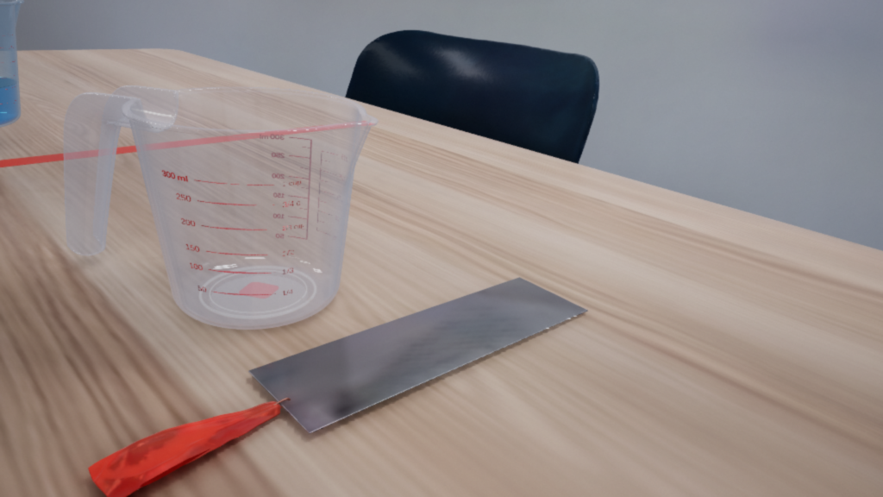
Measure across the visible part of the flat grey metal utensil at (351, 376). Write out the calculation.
Actual size ≈ 20.4 cm
Edge pixels: (88, 468), (568, 301)
Apparent size = √((568 − 88)² + (468 − 301)²) = 508 px
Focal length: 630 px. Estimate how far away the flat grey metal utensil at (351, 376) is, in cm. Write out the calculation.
Depth = focal length × actual size ÷ apparent size = 630 × 20.4 ÷ 508 = 25.3 cm
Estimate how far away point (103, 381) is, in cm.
22.5
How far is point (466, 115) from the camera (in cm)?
87.2
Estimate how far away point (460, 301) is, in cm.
29.6
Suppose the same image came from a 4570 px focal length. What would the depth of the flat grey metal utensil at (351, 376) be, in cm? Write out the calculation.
Depth = focal length × actual size ÷ apparent size = 4570 × 20.4 ÷ 508 = 183.5 cm
